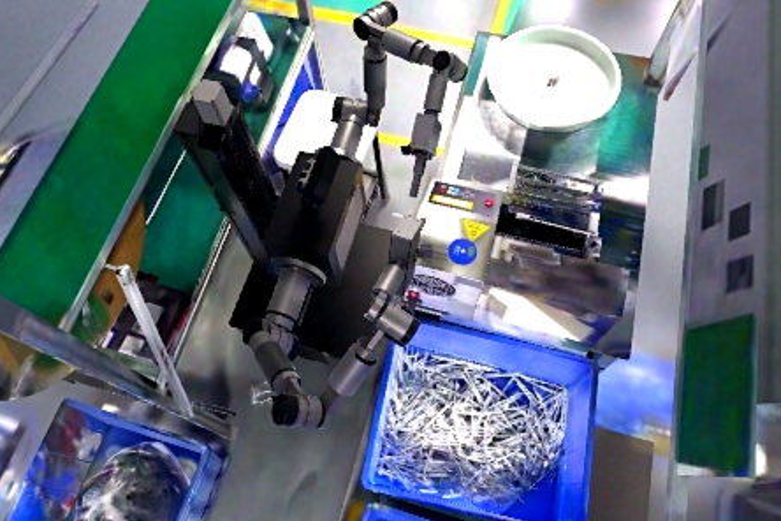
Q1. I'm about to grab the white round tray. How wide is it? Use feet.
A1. 1.3ft

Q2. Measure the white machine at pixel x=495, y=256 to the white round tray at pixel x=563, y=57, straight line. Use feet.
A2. 3.1ft

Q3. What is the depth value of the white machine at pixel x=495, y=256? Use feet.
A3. 4.4ft

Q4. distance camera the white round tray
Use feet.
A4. 6.4ft

